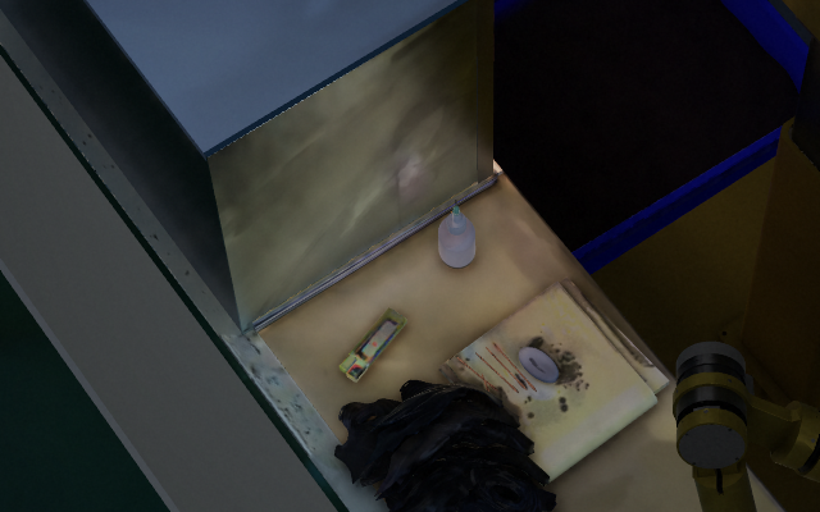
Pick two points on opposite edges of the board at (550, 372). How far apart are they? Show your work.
Real size ~ 17.6 cm
Opposite edges: (500, 321), (613, 435)
Size in the image = sqrt((613 - 500)**2 + (435 - 321)**2) = 161 px
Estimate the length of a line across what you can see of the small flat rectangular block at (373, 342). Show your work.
Real size ~ 9.0 cm
Opposite edges: (347, 375), (398, 313)
Size in the image = sqrt((398 - 347)**2 + (375 - 313)**2) = 80 px
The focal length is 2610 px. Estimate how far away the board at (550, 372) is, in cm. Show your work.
Distance = focal length * real size / size in the image = 2610 * 17.6 / 161 = 285.3 cm
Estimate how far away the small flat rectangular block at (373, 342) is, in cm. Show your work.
Distance = focal length * real size / size in the image = 2610 * 9.0 / 80 = 293.6 cm
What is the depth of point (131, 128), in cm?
270.7
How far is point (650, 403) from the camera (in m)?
2.741
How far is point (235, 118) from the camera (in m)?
2.466
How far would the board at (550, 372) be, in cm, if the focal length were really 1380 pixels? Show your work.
Distance = focal length * real size / size in the image = 1380 * 17.6 / 161 = 150.9 cm
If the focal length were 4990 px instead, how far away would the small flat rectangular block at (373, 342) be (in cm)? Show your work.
Distance = focal length * real size / size in the image = 4990 * 9.0 / 80 = 561.4 cm
